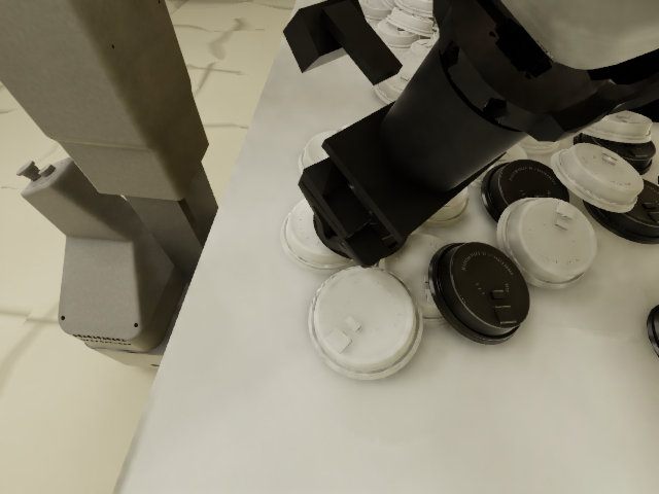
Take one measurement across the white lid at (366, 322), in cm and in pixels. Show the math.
True size ≈ 8.3 cm
Opposite edges: (308, 322), (423, 322)
Size in pixels = 423 − 308 = 115 px
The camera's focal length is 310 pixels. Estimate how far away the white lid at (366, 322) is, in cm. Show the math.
Depth = focal length × true size / size in pixels = 310 × 8.3 / 115 = 22.4 cm
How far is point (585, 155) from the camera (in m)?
0.295
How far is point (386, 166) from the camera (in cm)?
16.5
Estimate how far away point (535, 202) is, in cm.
26.4
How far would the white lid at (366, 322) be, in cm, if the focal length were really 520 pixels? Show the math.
Depth = focal length × true size / size in pixels = 520 × 8.3 / 115 = 37.5 cm
